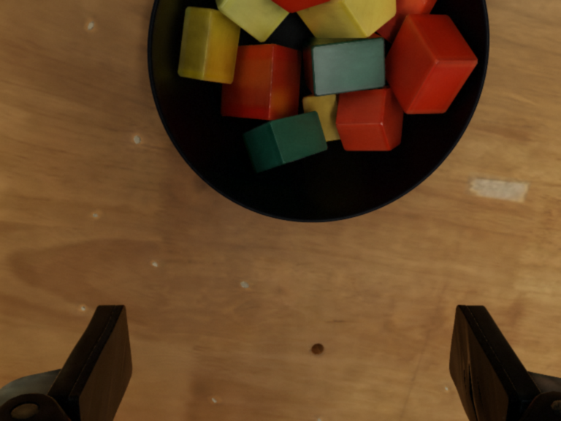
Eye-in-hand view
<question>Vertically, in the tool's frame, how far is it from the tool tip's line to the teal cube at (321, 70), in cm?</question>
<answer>4.1 centimeters up.</answer>
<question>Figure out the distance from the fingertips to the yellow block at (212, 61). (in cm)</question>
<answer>~18.9 centimeters.</answer>
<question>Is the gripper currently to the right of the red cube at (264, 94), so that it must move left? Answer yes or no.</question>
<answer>Yes.</answer>
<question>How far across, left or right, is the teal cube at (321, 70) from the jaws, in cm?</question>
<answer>2.0 centimeters right.</answer>
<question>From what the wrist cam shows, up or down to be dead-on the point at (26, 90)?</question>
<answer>Up.</answer>
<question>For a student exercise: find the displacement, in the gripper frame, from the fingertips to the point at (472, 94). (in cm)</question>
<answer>9.8 centimeters right, 3.0 centimeters up, 16.8 centimeters forward.</answer>
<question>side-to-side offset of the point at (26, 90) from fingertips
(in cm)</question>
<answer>15.2 centimeters left.</answer>
